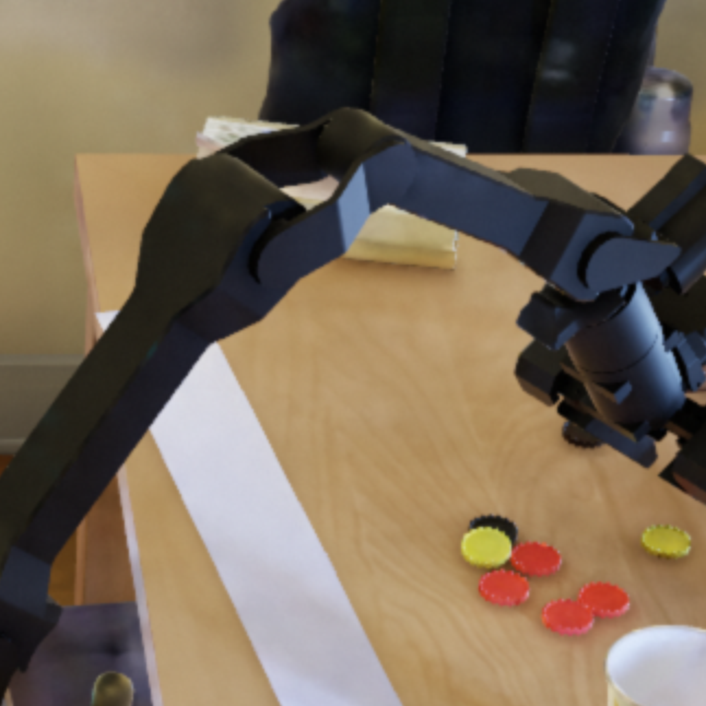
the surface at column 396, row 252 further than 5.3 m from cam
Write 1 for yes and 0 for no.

0

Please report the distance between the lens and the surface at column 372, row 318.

2.3 m

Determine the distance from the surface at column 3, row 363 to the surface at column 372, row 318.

1.2 m

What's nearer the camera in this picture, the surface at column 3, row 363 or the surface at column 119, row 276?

The surface at column 119, row 276

